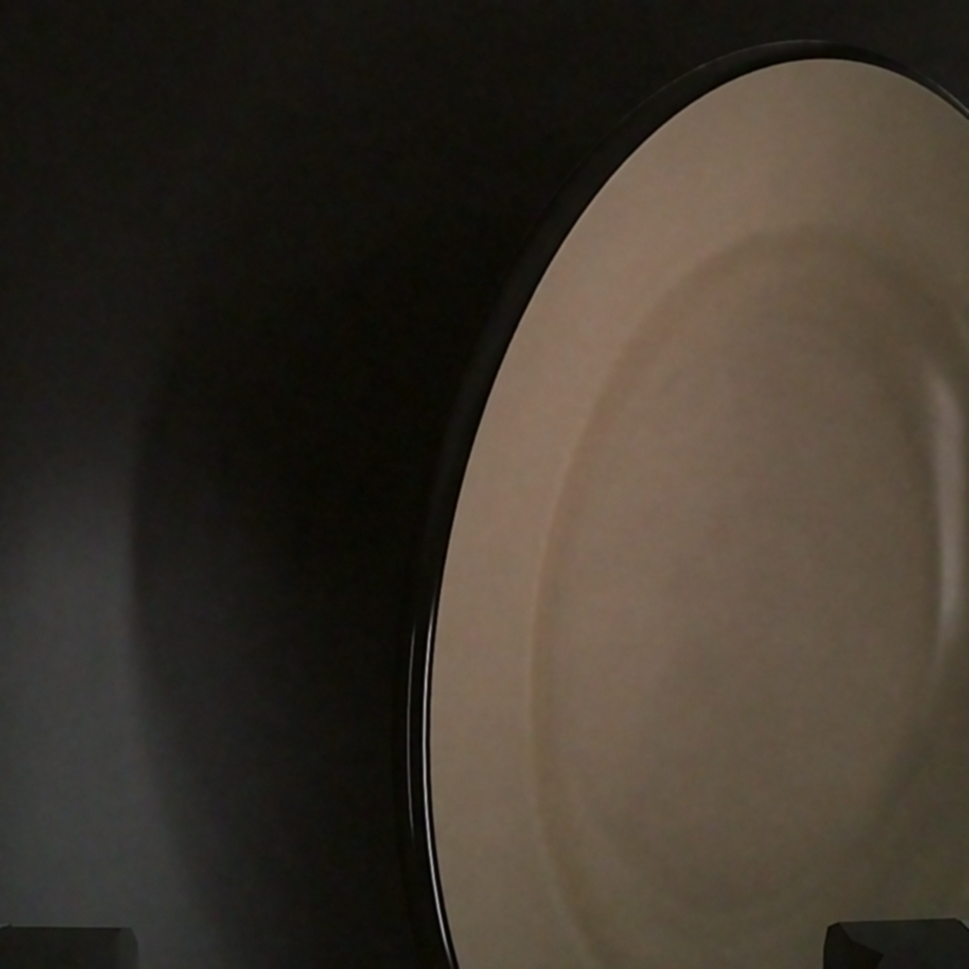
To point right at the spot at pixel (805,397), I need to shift 0.072 meters to the right and 0.053 meters up.
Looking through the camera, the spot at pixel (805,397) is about 0.232 meters away.
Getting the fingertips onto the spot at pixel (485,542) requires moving 0.001 meters to the right, 0.031 meters up and 0.065 meters forward.
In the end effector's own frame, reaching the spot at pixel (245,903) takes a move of 0.042 meters to the left, 0.037 meters down and 0.095 meters forward.
